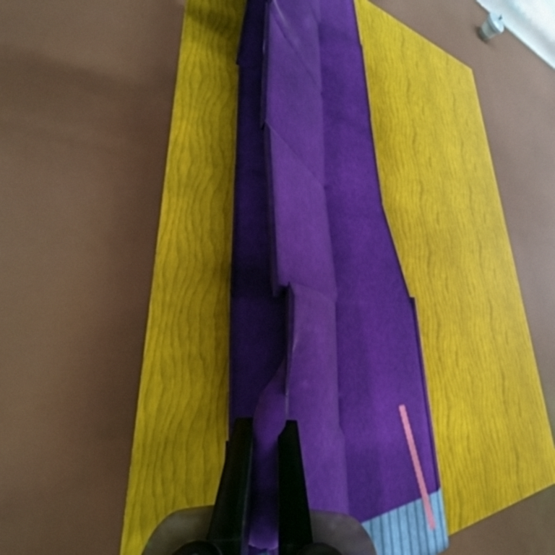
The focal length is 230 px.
Q1. Is the camera closer to the spot at pixel (538, 368) than to the spot at pixel (262, 353)? Format: JSON
A1. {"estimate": false}

Q2. Is the camera closer to the spot at pixel (544, 413) than to the spot at pixel (181, 239)? Format: JSON
A2. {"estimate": false}

Q3. Is the camera closer to the spot at pixel (175, 416) than to the spot at pixel (222, 222)? Format: JSON
A3. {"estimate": true}

Q4. what is distance of the spot at pixel (214, 275) to the camera
Measure in inches. Format: JSON
A4. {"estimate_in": 5.3}

